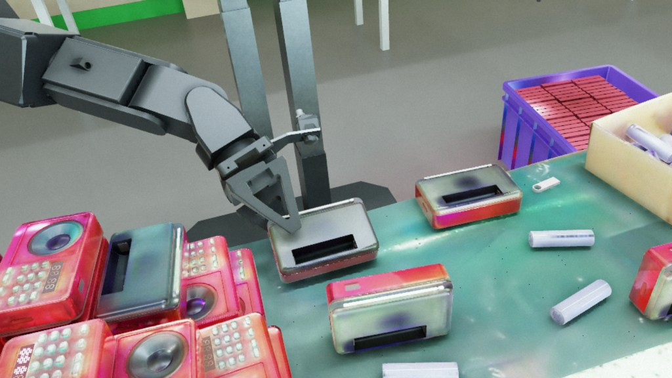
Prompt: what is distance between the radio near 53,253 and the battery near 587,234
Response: about 53.1 centimetres

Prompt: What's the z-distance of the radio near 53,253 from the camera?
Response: about 44.7 centimetres

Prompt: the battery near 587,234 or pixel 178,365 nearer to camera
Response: pixel 178,365

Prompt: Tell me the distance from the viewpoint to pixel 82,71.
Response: about 59.7 centimetres

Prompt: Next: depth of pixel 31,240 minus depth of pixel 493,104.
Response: about -186.5 centimetres

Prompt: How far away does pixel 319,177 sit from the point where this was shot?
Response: about 106.3 centimetres

